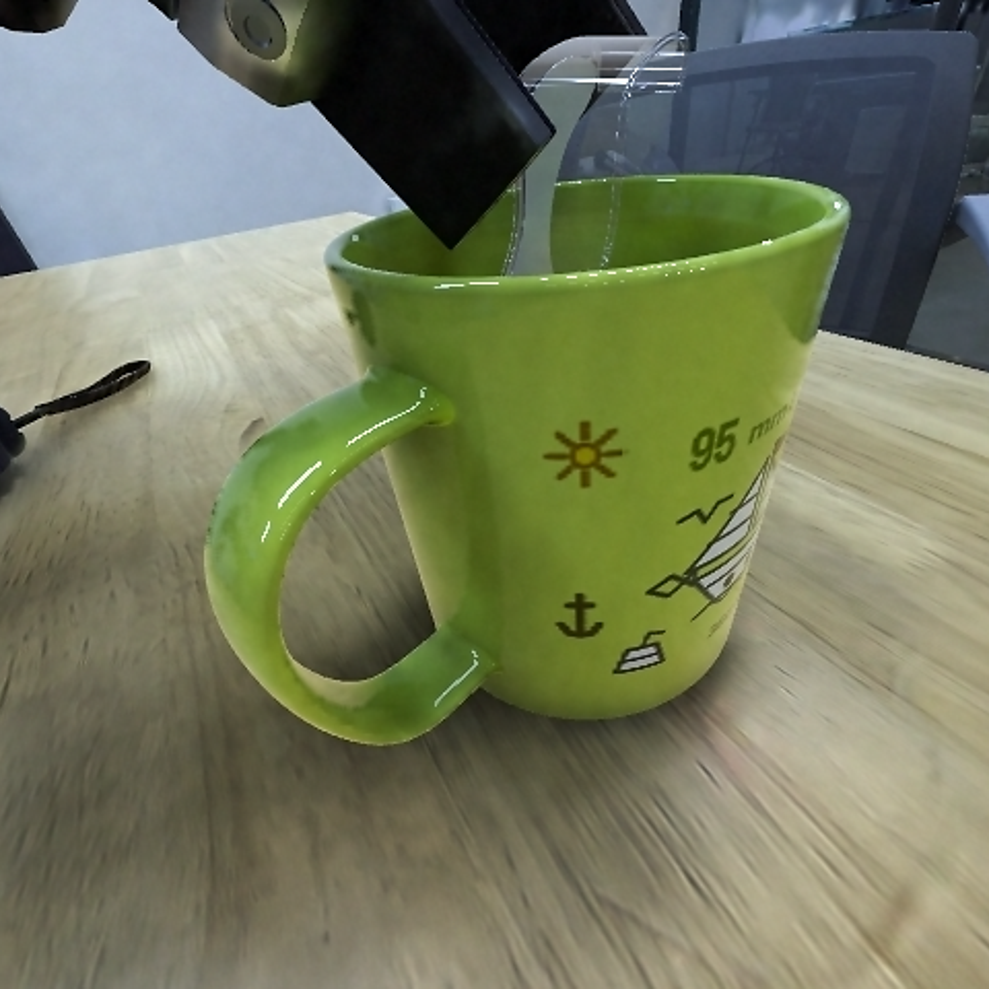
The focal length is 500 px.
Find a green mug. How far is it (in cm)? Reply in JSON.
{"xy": [549, 394], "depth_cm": 6.3}
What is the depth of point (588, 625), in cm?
9.1
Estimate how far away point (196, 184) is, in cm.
143.3
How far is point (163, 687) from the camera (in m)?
0.131
